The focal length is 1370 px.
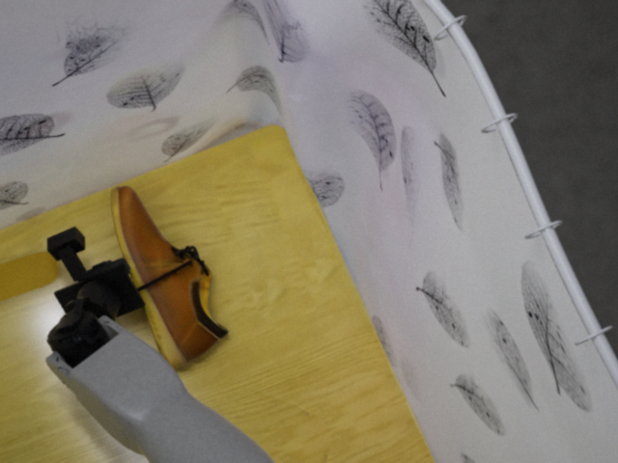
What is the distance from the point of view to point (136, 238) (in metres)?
1.856

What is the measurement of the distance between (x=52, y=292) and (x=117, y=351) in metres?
0.328

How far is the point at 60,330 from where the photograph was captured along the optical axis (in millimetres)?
1660

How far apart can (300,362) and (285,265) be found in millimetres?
141

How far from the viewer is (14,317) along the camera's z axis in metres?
1.910

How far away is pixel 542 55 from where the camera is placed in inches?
113.35

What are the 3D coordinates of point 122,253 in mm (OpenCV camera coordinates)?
(-253, 29, 1850)

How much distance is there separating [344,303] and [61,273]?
404mm

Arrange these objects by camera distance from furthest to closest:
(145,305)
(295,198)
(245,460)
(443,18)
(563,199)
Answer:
(563,199), (295,198), (145,305), (245,460), (443,18)

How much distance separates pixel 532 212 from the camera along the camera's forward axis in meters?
1.159

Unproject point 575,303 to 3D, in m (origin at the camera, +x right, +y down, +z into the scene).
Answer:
(0.222, 0.060, 1.143)

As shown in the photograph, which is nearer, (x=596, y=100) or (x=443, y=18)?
(x=443, y=18)

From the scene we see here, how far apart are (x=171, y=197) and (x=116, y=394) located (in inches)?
17.99

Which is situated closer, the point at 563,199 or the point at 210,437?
the point at 210,437

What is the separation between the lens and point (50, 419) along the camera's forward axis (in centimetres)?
188.4

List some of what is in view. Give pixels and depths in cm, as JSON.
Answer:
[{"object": "yellow insole", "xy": [28, 276], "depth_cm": 192.1}]

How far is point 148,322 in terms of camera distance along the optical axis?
6.322ft

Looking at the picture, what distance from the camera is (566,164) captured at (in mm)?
2829
